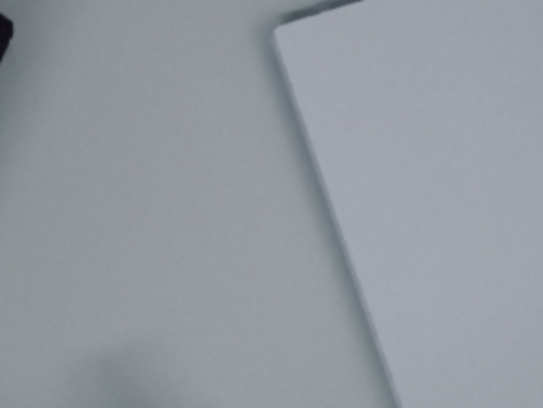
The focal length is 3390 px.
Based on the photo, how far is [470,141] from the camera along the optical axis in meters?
1.018

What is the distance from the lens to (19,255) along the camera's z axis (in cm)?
100.3

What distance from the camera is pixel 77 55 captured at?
1017mm

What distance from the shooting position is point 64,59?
40.01 inches

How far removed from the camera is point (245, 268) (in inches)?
39.80

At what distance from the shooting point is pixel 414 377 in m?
1.002

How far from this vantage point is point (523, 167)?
40.11 inches

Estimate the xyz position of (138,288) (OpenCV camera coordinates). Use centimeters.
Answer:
(-4.0, 2.5, 100.6)

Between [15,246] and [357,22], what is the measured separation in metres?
0.123

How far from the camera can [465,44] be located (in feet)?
3.359

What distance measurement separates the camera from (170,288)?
1.007m

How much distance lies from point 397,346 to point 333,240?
39 mm

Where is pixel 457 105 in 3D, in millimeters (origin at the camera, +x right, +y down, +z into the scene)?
(56, -30, 1020)

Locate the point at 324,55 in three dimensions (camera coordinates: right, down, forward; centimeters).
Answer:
(1.6, -4.4, 101.7)
